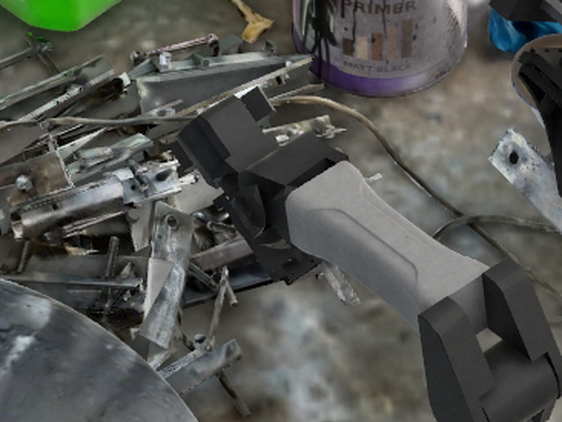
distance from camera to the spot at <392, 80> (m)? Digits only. 3.41
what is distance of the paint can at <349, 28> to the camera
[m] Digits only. 3.36
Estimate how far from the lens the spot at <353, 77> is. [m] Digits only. 3.41
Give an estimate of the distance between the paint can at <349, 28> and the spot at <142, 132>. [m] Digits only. 0.22
